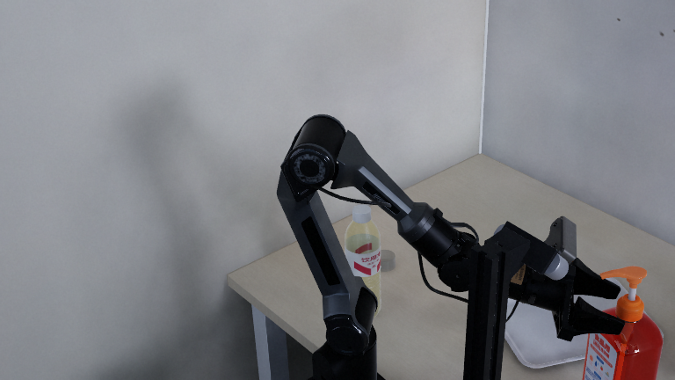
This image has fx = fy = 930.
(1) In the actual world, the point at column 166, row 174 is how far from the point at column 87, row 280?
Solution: 0.7 feet
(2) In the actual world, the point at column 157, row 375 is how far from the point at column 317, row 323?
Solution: 1.1 feet
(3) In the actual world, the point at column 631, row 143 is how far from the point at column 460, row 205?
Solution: 1.2 feet
